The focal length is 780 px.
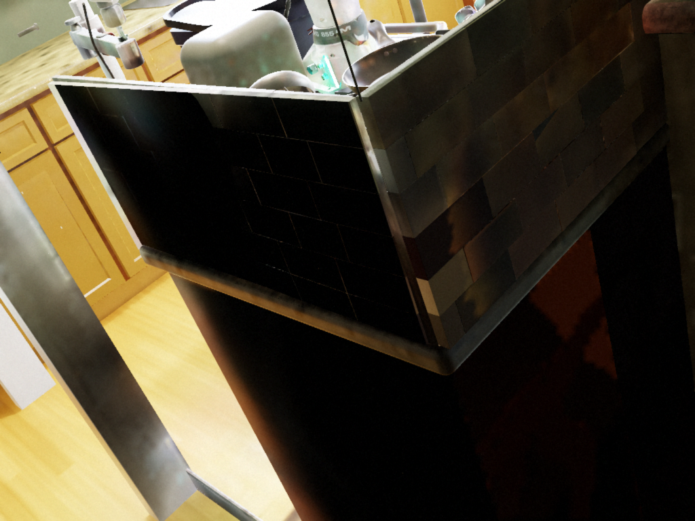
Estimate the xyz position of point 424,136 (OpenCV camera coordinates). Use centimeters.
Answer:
(7.2, -11.6, 73.5)

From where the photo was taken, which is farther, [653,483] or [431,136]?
[653,483]

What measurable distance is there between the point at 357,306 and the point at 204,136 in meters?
0.27

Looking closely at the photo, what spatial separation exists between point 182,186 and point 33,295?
32.19 inches

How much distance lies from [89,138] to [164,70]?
1869 millimetres

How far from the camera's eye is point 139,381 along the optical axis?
8.587 feet

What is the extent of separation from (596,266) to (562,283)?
0.08 meters

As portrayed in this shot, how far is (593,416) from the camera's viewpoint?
1112 mm

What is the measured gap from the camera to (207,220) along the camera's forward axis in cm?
104.9

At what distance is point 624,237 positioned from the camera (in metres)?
1.12

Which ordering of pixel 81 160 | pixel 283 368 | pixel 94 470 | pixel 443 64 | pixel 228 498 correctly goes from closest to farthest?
pixel 443 64 < pixel 283 368 < pixel 228 498 < pixel 94 470 < pixel 81 160

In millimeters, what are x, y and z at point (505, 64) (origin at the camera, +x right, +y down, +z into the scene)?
(163, -201, 804)

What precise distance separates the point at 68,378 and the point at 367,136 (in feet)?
4.33

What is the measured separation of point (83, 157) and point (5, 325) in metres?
0.65

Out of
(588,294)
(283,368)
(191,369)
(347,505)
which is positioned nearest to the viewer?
(588,294)

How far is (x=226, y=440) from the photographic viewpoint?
2232mm

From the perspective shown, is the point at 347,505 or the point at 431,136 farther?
the point at 347,505

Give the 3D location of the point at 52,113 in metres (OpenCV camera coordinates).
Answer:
(-1.010, -0.503, 2.679)

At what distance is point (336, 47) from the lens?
1.70 m

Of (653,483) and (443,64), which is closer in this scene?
(443,64)

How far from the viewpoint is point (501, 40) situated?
0.79 metres

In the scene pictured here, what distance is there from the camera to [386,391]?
0.99 meters

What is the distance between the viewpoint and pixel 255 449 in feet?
7.10
